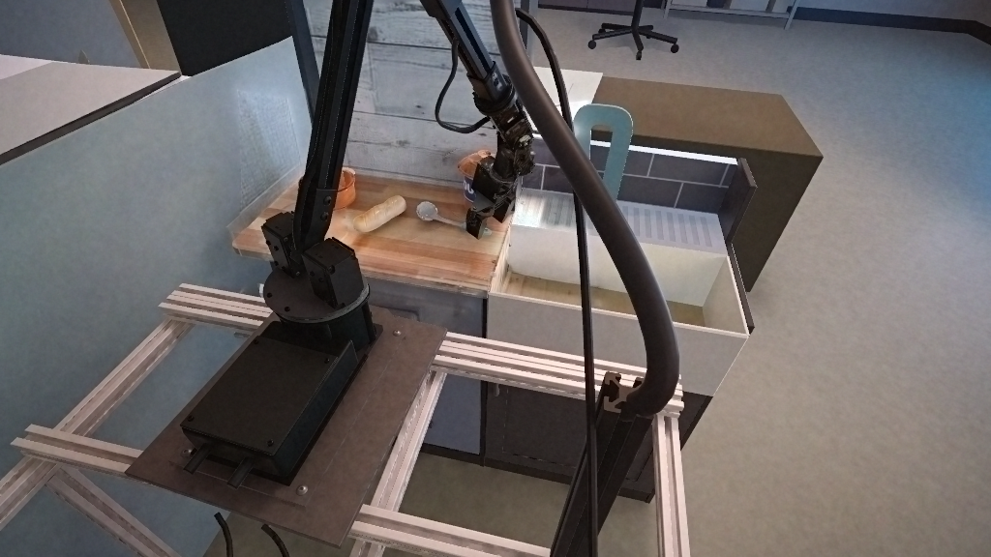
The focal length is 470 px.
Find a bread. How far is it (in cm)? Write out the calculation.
Pixel: (393, 207)
Edge pixels: (354, 229), (405, 201)
Size in the image = √((405 − 354)² + (229 − 201)²) = 58 px
Actual size ≈ 9.7 cm
Distance = focal length × actual size / size in the image = 470 × 9.7 / 58 = 78.6 cm
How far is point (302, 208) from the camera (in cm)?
37.8
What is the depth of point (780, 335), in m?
1.321
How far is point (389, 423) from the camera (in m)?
0.413
